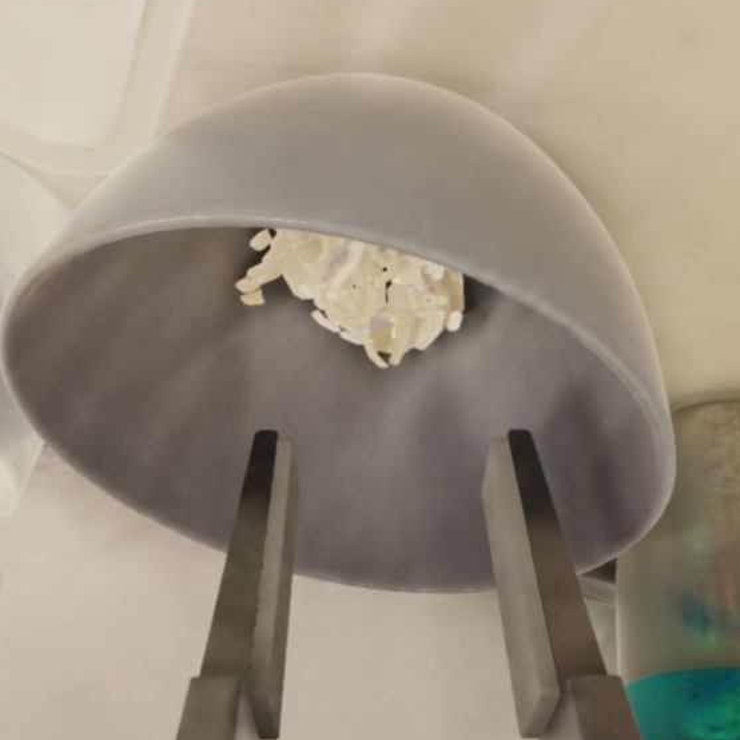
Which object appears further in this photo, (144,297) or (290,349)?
(290,349)

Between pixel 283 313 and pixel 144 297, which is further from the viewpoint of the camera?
pixel 283 313

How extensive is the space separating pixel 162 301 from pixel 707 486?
175 millimetres

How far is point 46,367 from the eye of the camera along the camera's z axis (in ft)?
0.520

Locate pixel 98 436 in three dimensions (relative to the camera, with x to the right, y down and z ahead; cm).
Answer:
(-7.2, 1.7, 18.2)

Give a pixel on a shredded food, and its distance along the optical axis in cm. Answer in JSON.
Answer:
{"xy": [309, 242], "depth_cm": 19.0}

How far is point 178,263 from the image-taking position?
0.641 ft

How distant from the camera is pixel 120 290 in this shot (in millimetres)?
179

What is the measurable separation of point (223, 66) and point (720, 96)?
12.0 cm

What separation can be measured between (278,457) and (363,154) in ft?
0.184

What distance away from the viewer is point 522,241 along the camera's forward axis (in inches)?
4.10

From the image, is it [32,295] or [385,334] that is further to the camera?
[385,334]

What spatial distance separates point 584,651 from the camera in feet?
0.330

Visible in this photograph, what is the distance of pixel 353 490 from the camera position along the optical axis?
221mm

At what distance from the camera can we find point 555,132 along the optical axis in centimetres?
17.4

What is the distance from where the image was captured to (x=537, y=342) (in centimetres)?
20.2

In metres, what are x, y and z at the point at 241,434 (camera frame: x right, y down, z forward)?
(-0.041, 0.021, 0.218)

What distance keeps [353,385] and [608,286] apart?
127mm
